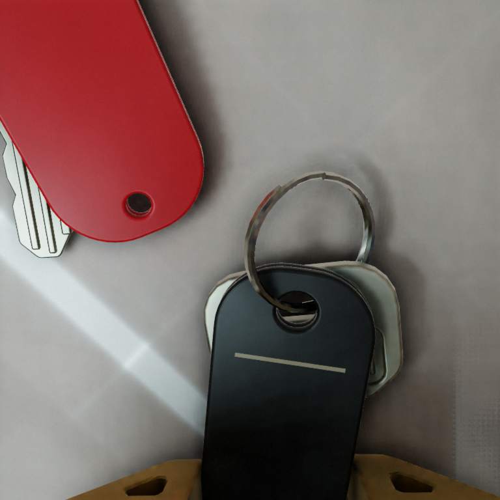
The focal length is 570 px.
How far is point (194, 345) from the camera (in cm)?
8.7
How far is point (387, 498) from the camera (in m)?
0.07
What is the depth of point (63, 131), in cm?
7.2
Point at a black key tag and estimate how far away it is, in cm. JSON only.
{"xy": [340, 356], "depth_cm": 7.6}
